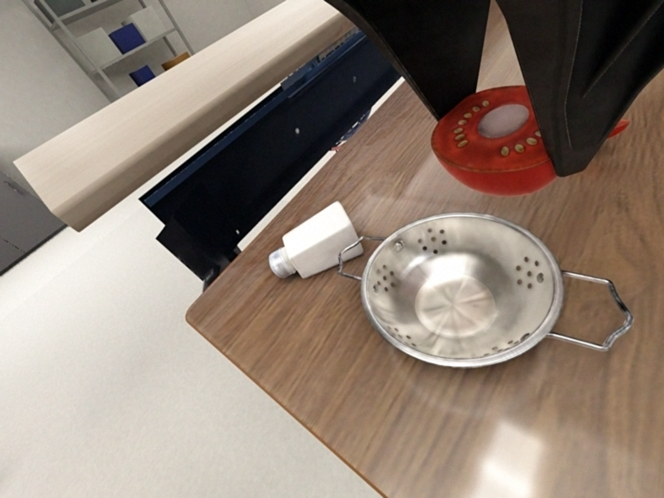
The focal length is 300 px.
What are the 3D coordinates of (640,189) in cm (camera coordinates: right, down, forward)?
(20.2, -3.9, 19.4)

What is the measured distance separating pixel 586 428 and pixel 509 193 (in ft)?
0.352

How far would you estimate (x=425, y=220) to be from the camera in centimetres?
19.4

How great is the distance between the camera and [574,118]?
87 millimetres

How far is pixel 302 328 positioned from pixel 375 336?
56mm

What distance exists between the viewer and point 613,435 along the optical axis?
12.4cm

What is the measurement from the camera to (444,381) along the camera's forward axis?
0.525 feet

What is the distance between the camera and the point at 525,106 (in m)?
0.119

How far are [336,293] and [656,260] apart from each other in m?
0.188

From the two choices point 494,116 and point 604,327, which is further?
point 604,327

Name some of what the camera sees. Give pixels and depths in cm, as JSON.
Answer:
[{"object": "silver colander", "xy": [495, 273], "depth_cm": 17.9}, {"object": "white salt shaker", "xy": [315, 250], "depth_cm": 23.1}]

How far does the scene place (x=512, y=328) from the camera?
6.03 inches

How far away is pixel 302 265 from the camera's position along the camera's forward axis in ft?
0.782

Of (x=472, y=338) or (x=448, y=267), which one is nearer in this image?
(x=472, y=338)

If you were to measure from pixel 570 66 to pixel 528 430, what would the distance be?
14.5 cm

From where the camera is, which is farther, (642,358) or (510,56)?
(510,56)

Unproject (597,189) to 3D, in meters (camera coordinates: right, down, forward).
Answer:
(0.184, -0.041, 0.205)

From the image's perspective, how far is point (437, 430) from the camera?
0.481 ft
